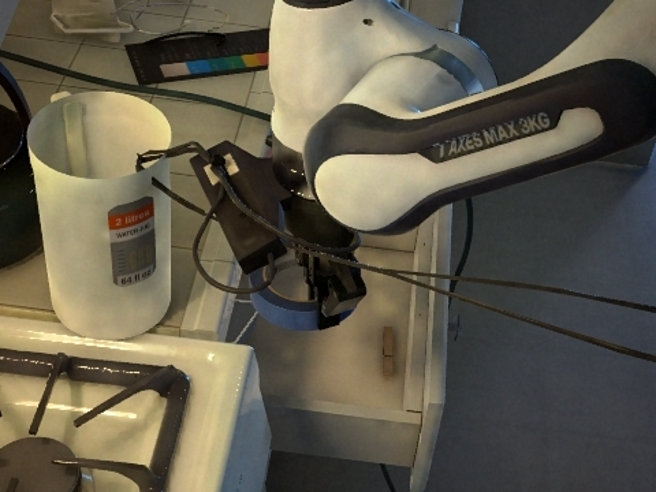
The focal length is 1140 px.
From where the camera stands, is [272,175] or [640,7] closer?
[640,7]

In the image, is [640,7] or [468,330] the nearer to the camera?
[640,7]

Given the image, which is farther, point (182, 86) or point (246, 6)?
point (246, 6)

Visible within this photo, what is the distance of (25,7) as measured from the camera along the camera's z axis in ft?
5.019

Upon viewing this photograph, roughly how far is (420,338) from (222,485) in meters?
0.378

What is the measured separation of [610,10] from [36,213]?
0.645 metres

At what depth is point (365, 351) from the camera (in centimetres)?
136.5

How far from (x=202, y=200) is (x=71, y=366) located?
0.274 m

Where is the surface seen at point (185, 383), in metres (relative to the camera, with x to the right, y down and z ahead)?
(-0.132, 0.127, 1.055)

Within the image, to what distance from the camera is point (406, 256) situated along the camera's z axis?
1.500 m

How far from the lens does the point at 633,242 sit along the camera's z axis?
270.6 cm

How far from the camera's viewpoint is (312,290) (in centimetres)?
106.3

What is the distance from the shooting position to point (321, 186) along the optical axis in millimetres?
784

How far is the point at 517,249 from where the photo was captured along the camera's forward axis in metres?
2.653

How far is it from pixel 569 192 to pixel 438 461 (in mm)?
943

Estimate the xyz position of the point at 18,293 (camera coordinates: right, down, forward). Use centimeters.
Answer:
(-30.5, 4.7, 113.0)

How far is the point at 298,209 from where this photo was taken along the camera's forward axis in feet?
3.117

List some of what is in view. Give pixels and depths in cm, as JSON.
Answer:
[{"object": "black card", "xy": [186, 53], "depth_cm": 147.4}, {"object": "burner grate", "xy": [79, 371], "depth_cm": 106.4}, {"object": "blue tape", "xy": [283, 315], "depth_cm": 106.7}, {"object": "translucent plastic pitcher", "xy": [88, 250], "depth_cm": 100.9}]
